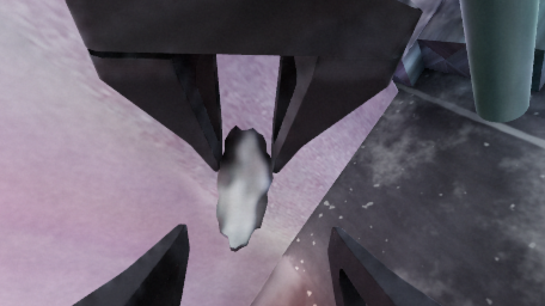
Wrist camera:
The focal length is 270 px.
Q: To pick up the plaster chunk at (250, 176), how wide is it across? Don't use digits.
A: Twenty-four millimetres
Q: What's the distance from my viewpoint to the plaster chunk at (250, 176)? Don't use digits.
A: One hundred twenty-six millimetres
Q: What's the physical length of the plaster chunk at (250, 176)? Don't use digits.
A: Fifty-seven millimetres
